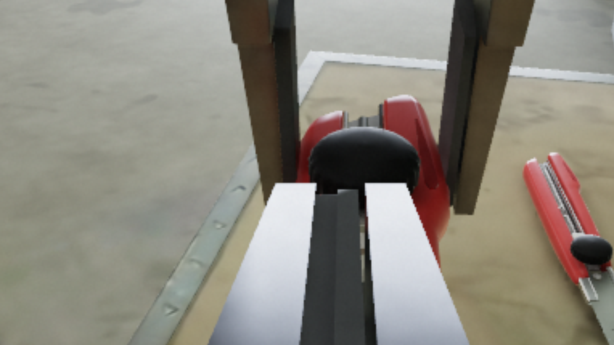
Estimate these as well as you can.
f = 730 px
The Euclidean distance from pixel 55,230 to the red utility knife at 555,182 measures 1470 millimetres.
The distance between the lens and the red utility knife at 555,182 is 475 millimetres.
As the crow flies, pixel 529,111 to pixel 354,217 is 548 millimetres.
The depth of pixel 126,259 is 1626 millimetres.
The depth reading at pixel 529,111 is 582 millimetres.
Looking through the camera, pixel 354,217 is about 65 millimetres away.
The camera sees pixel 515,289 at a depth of 392 millimetres.
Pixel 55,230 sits 1729 millimetres from the camera.
